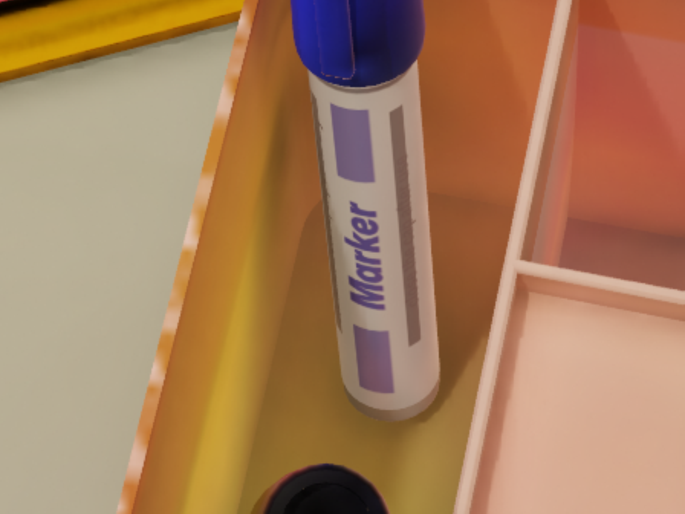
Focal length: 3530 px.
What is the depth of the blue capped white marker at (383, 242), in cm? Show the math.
Actual size ≈ 1.5 cm
Endpoints: (327, 247), (429, 238)
Size in pixels = √((429 - 327)² + (247 - 238)²) = 102 px
Depth = focal length · actual size / size in pixels = 3530 · 1.5 / 102 = 51.9 cm
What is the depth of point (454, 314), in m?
0.54
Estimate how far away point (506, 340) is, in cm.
44.8
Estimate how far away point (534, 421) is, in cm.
44.4
